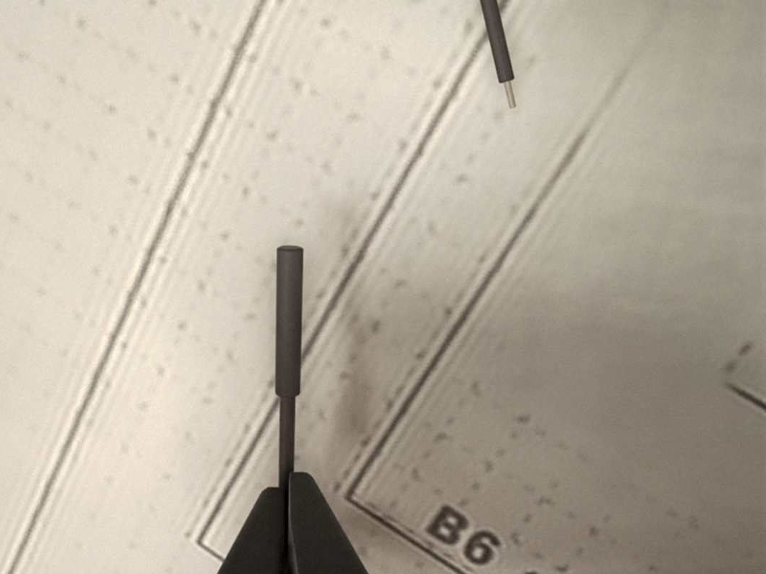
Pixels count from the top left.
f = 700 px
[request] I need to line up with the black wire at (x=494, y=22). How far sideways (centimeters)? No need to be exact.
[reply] 3 centimeters to the right
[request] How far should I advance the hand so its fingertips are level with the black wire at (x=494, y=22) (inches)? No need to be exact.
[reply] 1 inch
